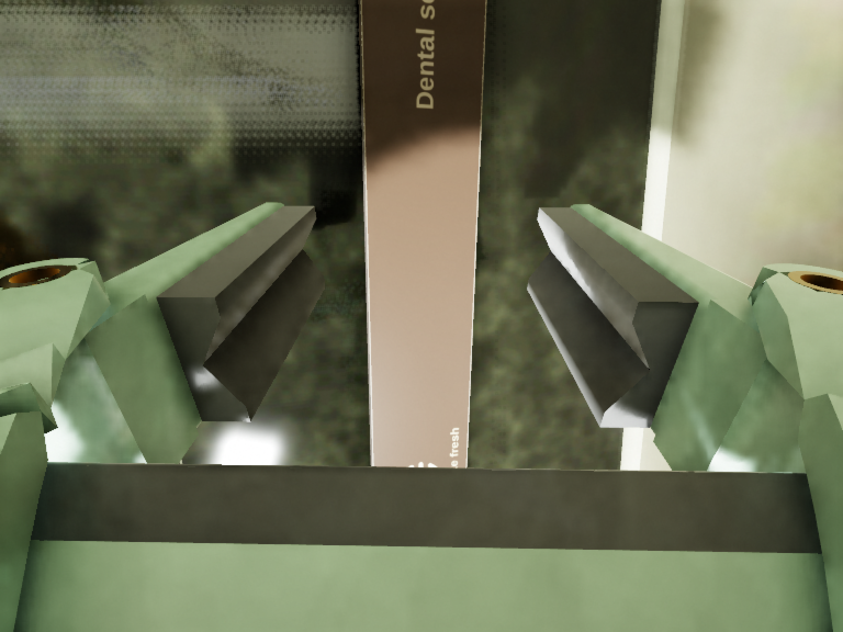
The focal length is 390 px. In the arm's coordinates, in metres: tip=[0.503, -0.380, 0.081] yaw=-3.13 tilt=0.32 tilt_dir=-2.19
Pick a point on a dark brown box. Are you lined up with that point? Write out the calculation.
Dark brown box: at (417, 59)
Where the gripper would land: (421, 242)
Gap right in the picture ≈ -0.001 m
Gap up in the picture ≈ 0.045 m
Picture right, in the arm's axes = (cos(yaw), sin(yaw)) = (cos(-3.13), sin(-3.13)) = (-1.000, -0.012)
Picture up, in the arm's axes = (-sin(yaw), cos(yaw)) = (0.012, -1.000)
Move = gap right × picture right + gap up × picture up = -0.001 × (-1.000, -0.012) + 0.045 × (0.012, -1.000) = (0.002, -0.045) m
New position = tip + move = (0.503, -0.380) + (0.002, -0.045) = (0.505, -0.425) m
Length of the move = √(0.002² + (-0.045)²) = 0.045 m
Lined up (within 0.02 m)? 0.045 ≥ 0.02, so no
